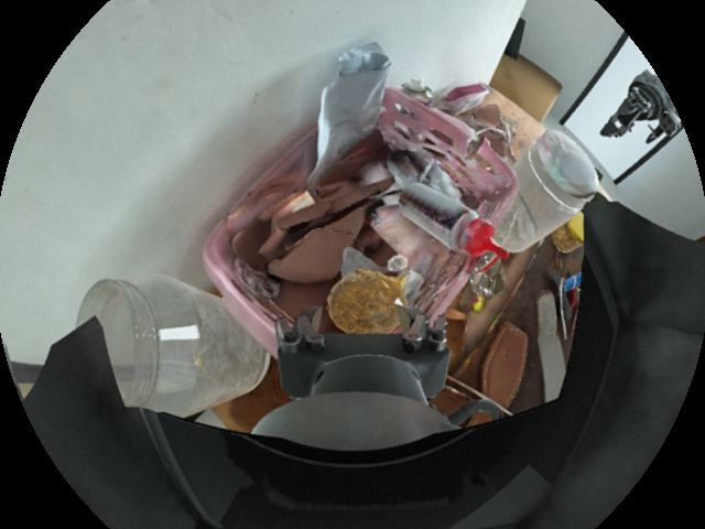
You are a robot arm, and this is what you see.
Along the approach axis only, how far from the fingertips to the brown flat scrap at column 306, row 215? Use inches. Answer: 3.2 inches
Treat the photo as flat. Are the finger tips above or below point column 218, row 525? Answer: above
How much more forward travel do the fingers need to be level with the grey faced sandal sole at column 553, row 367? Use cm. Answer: 3.7 centimetres
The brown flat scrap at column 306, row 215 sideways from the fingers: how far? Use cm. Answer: 6.5 centimetres to the left
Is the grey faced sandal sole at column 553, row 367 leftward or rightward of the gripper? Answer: right
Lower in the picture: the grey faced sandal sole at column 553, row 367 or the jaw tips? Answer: the grey faced sandal sole at column 553, row 367
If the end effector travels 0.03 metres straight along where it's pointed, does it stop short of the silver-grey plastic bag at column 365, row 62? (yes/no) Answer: no
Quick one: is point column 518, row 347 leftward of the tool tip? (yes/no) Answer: no
